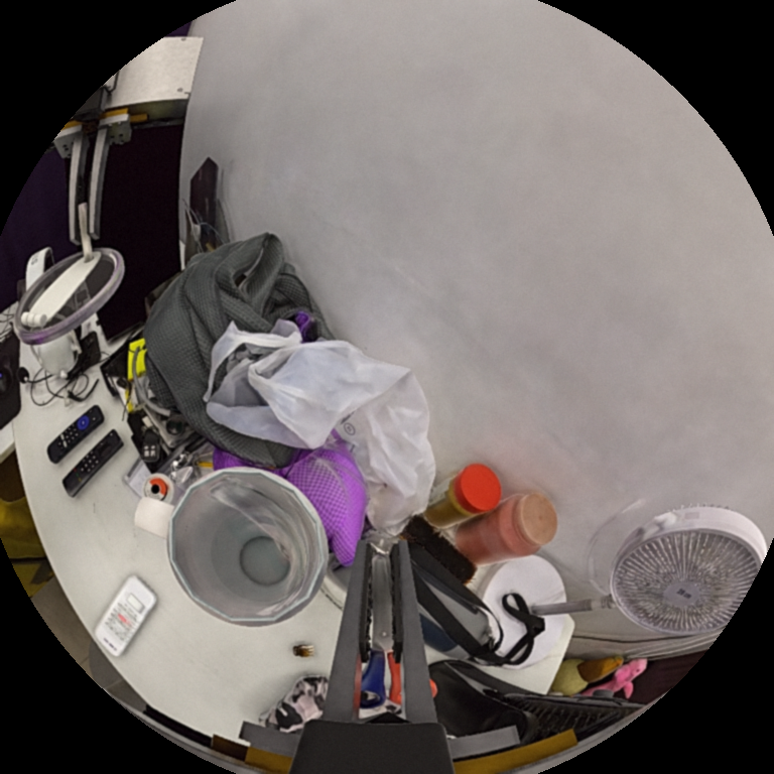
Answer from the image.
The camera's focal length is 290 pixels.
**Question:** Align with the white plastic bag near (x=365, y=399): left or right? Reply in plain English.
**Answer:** From the hand's current position, the white plastic bag near (x=365, y=399) is to the left.

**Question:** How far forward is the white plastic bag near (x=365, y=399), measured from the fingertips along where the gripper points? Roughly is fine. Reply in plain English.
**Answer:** The remaining forward travel before the fingers are even with the white plastic bag near (x=365, y=399) is 18 cm.

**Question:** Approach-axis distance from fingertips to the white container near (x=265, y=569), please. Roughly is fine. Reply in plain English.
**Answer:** Looking down the gripper's axis, the fingertips are behind the white container near (x=265, y=569) by 14 cm.

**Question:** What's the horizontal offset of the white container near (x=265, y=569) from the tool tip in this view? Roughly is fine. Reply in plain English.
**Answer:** Measured sideways from the fingers, the position of the white container near (x=265, y=569) is 16 cm left.

